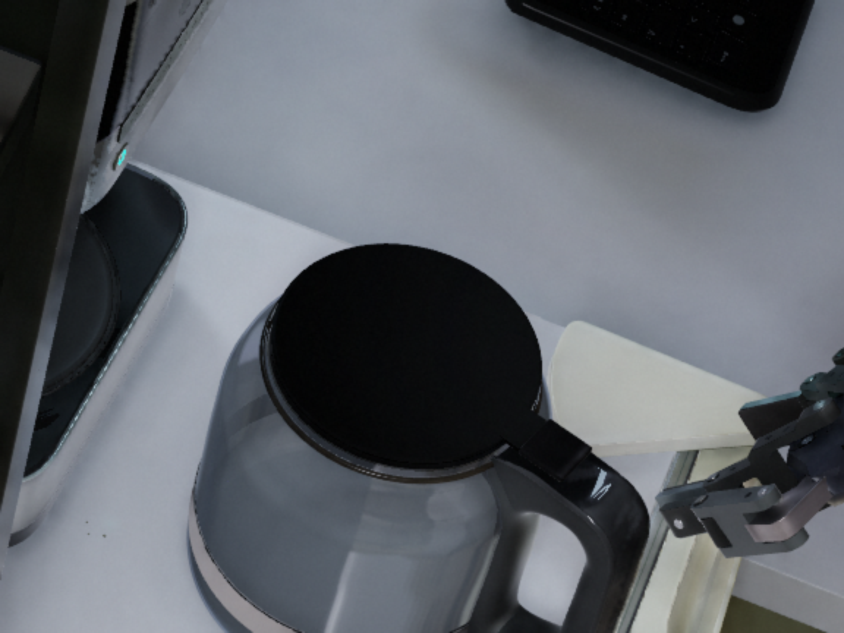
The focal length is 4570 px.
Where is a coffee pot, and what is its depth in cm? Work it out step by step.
Pixel: (406, 506)
Endpoints: (205, 438), (576, 438)
Apparent size = 576 − 205 = 371 px
Actual size ≈ 16.3 cm
Depth = focal length × actual size / apparent size = 4570 × 16.3 / 371 = 200.8 cm
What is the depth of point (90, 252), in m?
2.073
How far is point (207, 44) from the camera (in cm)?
241.3
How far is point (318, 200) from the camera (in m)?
2.361
